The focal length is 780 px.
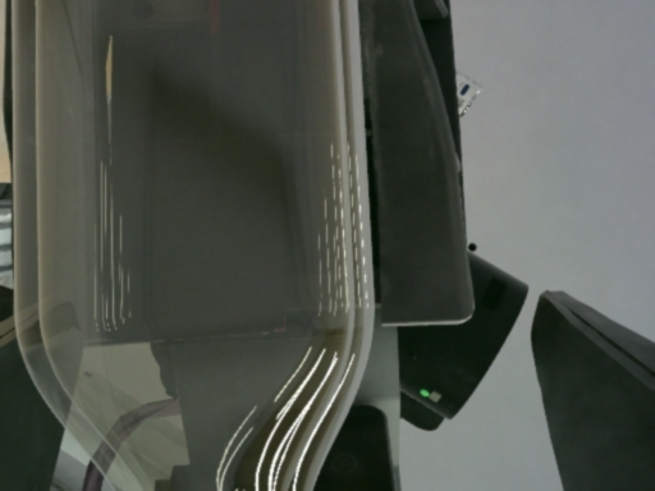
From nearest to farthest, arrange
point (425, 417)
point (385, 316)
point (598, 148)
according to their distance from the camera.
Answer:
point (385, 316)
point (425, 417)
point (598, 148)

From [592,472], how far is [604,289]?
0.751 meters

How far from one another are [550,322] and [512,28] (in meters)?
0.748

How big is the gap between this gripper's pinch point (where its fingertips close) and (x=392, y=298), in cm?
3.8

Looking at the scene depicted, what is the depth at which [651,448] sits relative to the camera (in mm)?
99

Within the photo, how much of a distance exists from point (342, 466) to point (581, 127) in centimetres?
71.5

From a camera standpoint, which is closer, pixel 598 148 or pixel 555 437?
pixel 555 437

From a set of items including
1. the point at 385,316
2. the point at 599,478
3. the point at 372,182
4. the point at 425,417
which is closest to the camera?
the point at 599,478

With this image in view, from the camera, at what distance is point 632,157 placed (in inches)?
32.13

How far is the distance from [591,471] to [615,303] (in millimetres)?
754

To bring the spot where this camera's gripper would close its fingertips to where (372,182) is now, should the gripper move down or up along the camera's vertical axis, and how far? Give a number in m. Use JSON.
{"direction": "up", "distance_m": 0.024}

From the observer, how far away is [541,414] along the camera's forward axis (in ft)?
2.761

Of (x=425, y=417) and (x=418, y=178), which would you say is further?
(x=425, y=417)

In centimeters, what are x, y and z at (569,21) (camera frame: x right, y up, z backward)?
(25.5, 23.6, -81.7)

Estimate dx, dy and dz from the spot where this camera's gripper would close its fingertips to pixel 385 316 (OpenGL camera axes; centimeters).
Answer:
(1.7, -0.9, -3.2)

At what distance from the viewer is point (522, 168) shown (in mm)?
832

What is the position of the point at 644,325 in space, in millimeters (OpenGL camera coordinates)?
(335, -85, -823)

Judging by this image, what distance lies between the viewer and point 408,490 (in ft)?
2.838

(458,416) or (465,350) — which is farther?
(458,416)

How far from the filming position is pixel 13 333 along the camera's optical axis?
120mm

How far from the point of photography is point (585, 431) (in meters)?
0.123

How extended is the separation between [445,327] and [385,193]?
0.101 metres

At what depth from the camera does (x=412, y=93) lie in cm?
16.2

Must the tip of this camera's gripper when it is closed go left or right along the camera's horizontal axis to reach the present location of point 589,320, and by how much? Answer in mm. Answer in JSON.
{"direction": "right", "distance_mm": 47}

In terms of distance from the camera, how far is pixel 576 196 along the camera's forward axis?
82.6 centimetres

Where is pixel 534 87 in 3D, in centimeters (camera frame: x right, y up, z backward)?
(22.0, 16.8, -82.6)

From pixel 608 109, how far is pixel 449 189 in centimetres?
71.1
